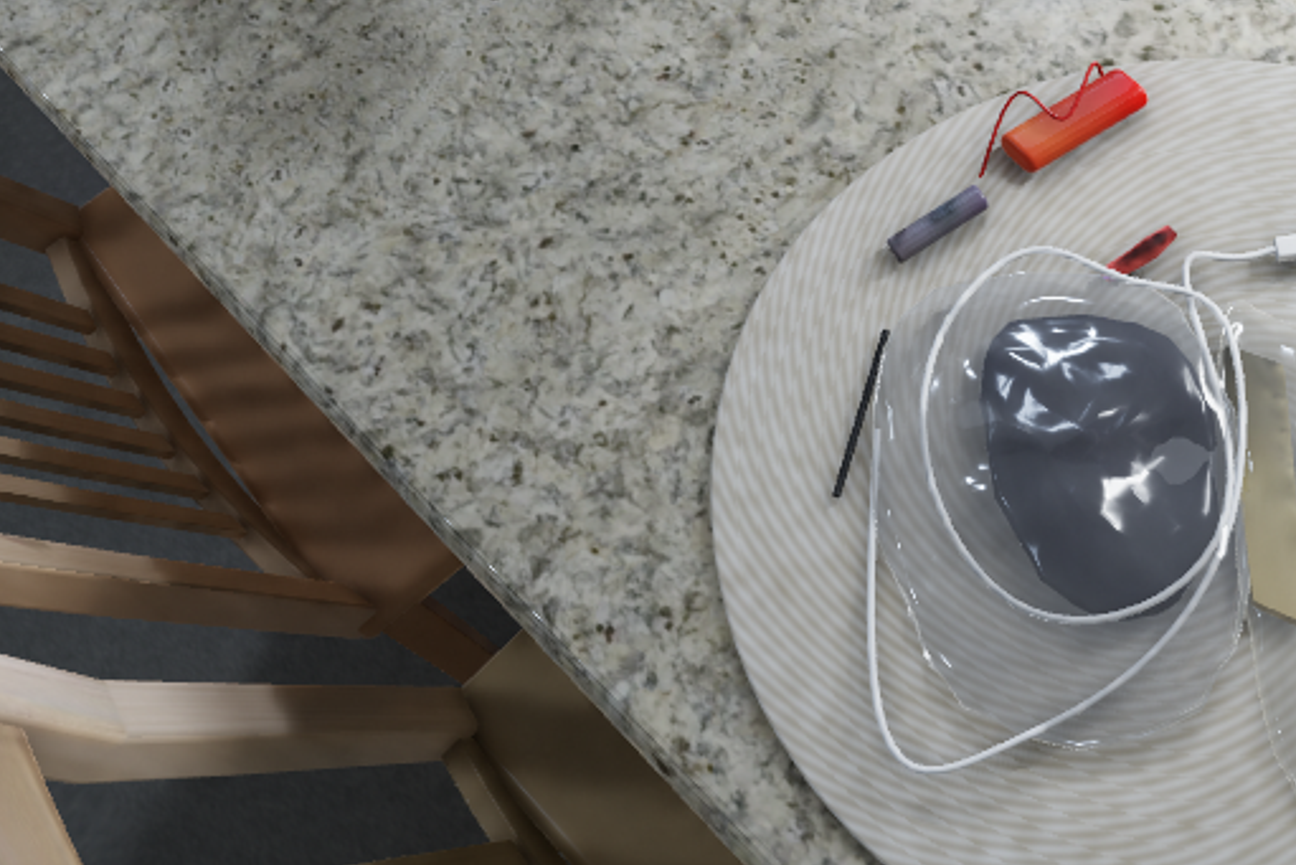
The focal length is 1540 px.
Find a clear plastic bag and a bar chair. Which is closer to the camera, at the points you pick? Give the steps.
Clear plastic bag: pixel (1030, 554), depth ≈ 65.9 cm
Bar chair: pixel (310, 485), depth ≈ 111.9 cm
Compare the depths: 65.9 < 111.9
Closer to the camera: clear plastic bag
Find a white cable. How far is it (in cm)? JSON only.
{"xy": [1294, 249], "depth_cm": 71.5}
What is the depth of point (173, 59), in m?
0.866
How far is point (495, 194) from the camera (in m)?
0.803
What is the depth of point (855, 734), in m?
0.658
